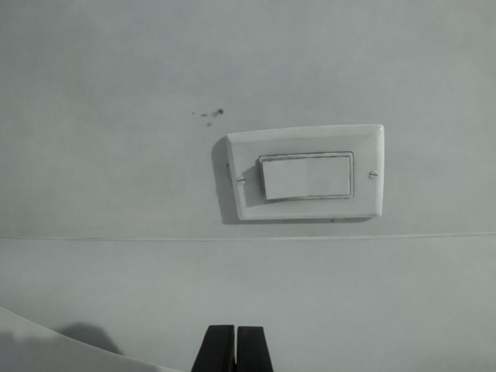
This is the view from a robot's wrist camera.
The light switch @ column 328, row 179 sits 14.5 centimeters from the gripper's fingertips.
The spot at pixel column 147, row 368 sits 6.2 centimeters from the gripper's fingertips.
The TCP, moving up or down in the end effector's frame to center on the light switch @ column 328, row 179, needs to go 6.9 centimeters up.
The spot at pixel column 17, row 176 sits 38.1 centimeters from the gripper's fingertips.
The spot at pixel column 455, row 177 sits 20.3 centimeters from the gripper's fingertips.
